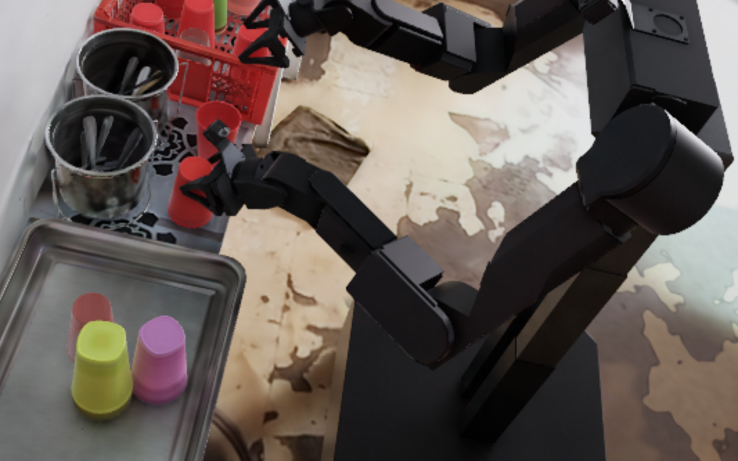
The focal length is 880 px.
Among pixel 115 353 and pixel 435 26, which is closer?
pixel 115 353

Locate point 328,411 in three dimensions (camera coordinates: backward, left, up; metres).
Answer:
(-2.073, 0.094, -0.425)

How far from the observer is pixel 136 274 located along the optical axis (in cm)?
137.4

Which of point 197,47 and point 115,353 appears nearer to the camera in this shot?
point 115,353

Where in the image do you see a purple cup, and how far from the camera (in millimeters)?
[157, 380], 1208 millimeters

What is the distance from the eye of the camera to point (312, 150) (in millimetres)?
2623

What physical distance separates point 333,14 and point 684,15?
20.23 inches

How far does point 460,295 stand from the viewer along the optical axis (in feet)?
3.936

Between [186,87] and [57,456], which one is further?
[186,87]

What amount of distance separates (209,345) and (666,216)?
695 mm

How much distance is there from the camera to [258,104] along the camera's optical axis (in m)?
1.577

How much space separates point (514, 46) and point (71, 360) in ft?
2.750

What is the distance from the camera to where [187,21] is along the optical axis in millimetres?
1623

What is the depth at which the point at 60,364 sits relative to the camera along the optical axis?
1259 mm

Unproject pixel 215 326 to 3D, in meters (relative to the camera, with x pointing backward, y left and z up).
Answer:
(-1.352, 0.234, -0.146)

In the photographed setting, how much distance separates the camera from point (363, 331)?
2003 millimetres

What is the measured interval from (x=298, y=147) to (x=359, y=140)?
187 millimetres

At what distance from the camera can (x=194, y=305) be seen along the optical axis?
4.474ft

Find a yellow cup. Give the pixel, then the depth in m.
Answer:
(101, 345), 1.127 m
